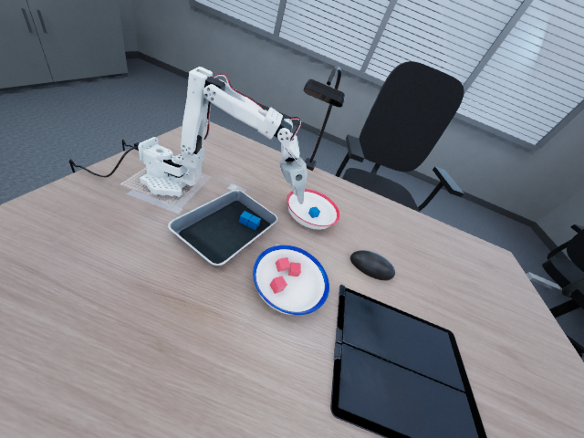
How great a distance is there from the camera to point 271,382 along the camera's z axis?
1.057 ft

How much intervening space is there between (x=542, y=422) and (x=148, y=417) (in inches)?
24.57

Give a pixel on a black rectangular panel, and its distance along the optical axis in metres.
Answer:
(382, 386), 0.358 metres

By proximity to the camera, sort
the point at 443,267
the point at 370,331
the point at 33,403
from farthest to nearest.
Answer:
the point at 443,267 > the point at 370,331 > the point at 33,403

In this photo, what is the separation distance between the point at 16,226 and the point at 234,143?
0.54m

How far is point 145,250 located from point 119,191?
0.561ft

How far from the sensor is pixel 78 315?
1.019 ft

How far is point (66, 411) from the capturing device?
0.25m

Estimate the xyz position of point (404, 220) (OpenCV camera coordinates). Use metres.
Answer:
(0.364, 0.004, 0.750)

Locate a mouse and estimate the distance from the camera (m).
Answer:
(384,270), 0.514 m

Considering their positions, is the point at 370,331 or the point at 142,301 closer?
the point at 142,301

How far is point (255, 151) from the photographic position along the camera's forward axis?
77.5cm

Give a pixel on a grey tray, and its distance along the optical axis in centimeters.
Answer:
(176, 227), 44.8 centimeters

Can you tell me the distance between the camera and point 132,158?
0.57 meters

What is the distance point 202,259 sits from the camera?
0.43 metres

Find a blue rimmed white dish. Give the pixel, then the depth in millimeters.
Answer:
(312, 279), 455 millimeters

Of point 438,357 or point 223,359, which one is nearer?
point 223,359

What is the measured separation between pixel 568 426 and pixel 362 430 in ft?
1.35

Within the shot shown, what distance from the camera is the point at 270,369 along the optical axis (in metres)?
0.33

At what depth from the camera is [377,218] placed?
709 mm

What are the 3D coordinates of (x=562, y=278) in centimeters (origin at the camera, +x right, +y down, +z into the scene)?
(159.5, 35.2, 136.8)
